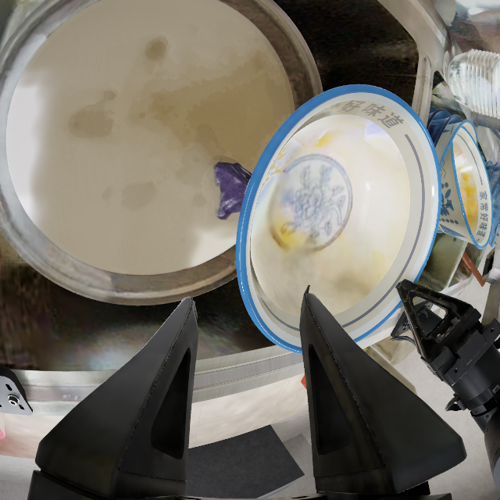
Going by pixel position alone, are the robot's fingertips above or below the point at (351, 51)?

Below.

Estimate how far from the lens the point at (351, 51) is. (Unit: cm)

Approximately 27.3 cm.

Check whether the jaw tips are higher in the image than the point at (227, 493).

Yes.

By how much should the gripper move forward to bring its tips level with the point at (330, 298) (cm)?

Approximately 9.0 cm.

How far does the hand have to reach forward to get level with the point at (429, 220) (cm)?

Approximately 10.9 cm.

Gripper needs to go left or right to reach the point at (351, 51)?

Right.

